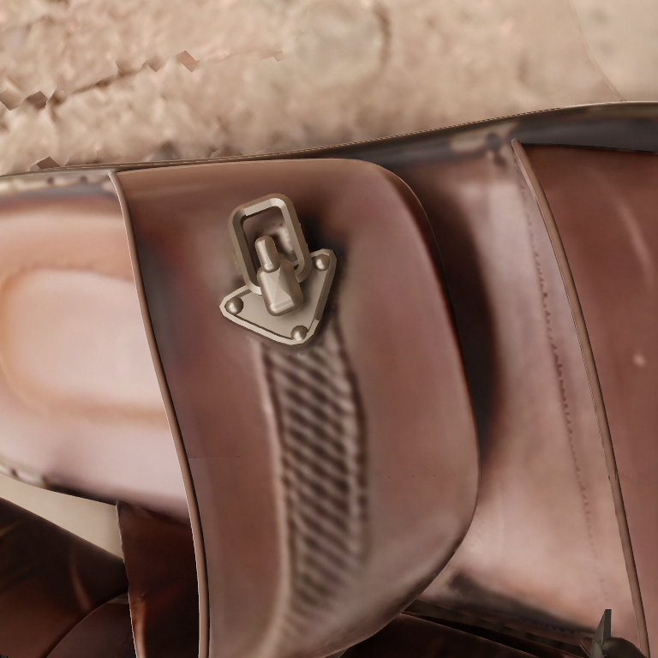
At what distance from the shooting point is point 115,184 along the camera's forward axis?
17.4 centimetres

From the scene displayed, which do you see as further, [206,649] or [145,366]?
[145,366]

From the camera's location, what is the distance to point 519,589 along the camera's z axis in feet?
0.600

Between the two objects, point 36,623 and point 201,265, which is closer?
point 201,265

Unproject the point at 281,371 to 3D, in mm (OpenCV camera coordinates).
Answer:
(-9, 8, 136)

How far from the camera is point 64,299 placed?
0.665ft

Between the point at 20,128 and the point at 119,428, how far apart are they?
9.9 centimetres

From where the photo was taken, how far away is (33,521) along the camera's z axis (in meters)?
0.197

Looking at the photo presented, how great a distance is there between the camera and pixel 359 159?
0.568ft

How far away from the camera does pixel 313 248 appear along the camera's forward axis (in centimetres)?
14.1

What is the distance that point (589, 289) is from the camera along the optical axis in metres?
0.137

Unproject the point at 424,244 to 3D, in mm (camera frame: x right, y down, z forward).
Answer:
(17, -15, 138)

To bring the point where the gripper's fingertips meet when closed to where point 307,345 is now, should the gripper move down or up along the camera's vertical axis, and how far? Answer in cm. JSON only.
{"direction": "up", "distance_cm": 4.2}

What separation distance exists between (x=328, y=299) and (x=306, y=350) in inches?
0.40

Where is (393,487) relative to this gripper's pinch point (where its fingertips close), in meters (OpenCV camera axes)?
(0.014, -0.017, 0.036)

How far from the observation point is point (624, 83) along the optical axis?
0.172m

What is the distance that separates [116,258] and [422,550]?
0.369ft

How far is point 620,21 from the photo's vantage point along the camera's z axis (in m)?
0.170

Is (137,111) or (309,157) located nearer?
(309,157)

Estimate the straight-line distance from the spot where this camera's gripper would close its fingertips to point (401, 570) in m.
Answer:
0.041

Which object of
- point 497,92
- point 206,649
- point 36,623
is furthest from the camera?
point 497,92

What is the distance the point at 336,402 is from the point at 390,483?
0.017 m

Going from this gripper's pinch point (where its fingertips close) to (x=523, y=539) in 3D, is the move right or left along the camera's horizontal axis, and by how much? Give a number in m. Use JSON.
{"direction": "right", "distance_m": 0.049}

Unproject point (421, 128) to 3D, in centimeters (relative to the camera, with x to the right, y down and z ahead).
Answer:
(2.4, -5.2, 19.7)

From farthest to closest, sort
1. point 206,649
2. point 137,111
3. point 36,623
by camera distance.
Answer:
point 137,111 > point 36,623 > point 206,649

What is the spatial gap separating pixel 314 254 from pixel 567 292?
0.047 meters

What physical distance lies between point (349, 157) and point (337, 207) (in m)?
0.034
